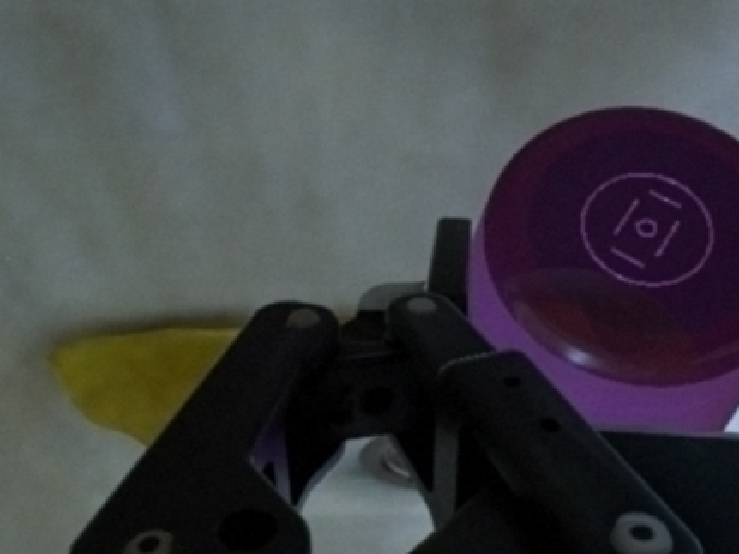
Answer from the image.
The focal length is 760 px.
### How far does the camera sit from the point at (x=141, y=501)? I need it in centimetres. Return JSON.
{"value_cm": 8.3}

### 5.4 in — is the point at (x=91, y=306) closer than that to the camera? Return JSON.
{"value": false}

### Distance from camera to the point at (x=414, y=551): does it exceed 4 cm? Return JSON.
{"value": true}

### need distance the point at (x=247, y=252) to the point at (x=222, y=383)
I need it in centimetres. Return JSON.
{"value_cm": 16.5}

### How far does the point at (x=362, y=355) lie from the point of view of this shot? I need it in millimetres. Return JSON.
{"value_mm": 118}

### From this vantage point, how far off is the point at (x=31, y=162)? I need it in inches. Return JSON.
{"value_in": 9.1}

